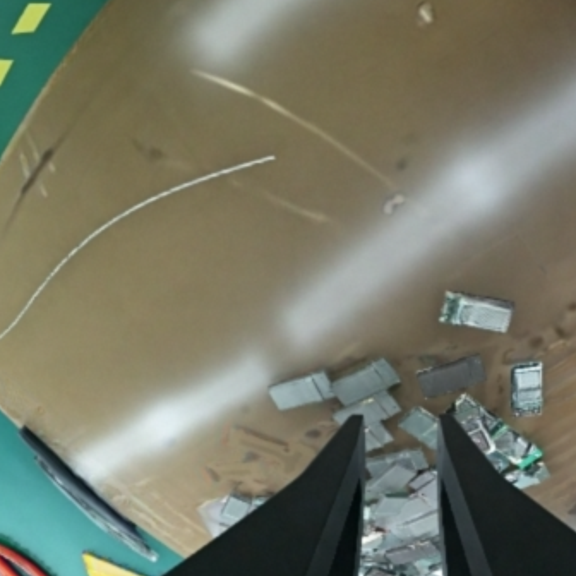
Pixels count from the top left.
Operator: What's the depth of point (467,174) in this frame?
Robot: 0.10 m.
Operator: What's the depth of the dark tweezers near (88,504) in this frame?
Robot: 0.18 m.
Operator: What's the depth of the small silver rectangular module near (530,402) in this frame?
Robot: 0.12 m.
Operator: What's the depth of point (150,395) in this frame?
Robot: 0.15 m.
